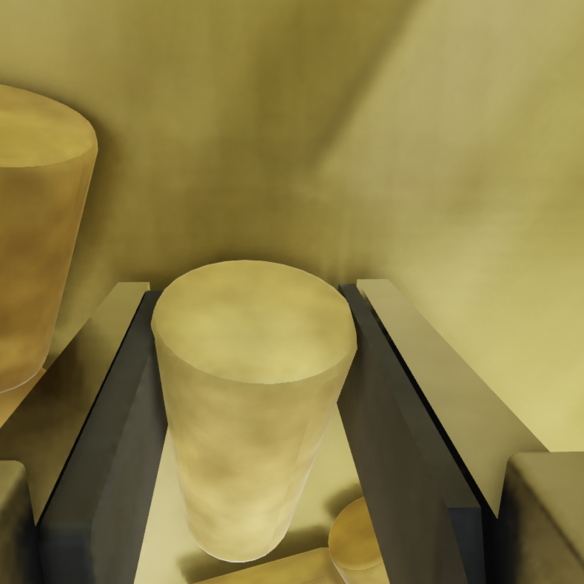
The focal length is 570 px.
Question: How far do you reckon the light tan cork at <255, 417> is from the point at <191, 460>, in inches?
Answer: 0.5 in

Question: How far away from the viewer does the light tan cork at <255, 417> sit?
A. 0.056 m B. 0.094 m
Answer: A

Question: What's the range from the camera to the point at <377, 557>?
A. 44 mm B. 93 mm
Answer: B

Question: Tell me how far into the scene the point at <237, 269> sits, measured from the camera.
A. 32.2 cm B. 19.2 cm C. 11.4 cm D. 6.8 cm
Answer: D

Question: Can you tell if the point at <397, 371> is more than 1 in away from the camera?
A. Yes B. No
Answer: A

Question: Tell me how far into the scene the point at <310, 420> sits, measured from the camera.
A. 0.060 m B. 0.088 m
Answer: A

